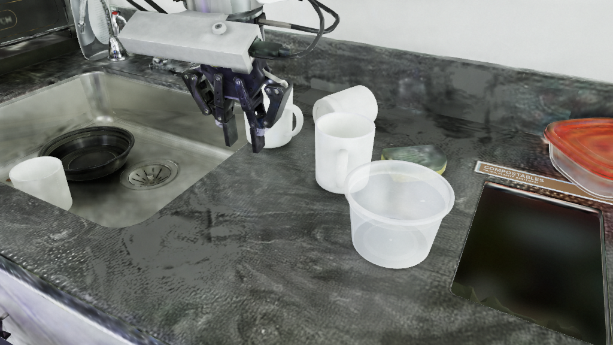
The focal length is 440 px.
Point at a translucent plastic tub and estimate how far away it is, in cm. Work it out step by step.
Position in the image: (390, 191)
Opposite edges: (398, 160), (398, 268)
Span in pixels = 268 - 160 = 108 px
Physical span ≈ 12.7 cm
Depth = focal length * physical span / span in pixels = 440 * 12.7 / 108 = 51.7 cm
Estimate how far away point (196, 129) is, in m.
0.950
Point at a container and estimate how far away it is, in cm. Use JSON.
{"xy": [563, 161], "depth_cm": 61.6}
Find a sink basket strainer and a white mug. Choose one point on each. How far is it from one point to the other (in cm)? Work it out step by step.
Sink basket strainer: at (145, 172), depth ≈ 93.5 cm
White mug: at (339, 130), depth ≈ 61.9 cm
Offset across the image ≈ 39.4 cm
Depth offset = 93.5 - 61.9 = 31.6 cm
Straight-line distance = sqrt(offset across the image^2 + depth offset^2) = sqrt(39.4^2 + 31.6^2) = 50.5 cm
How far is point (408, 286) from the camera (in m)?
0.458
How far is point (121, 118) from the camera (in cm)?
105.4
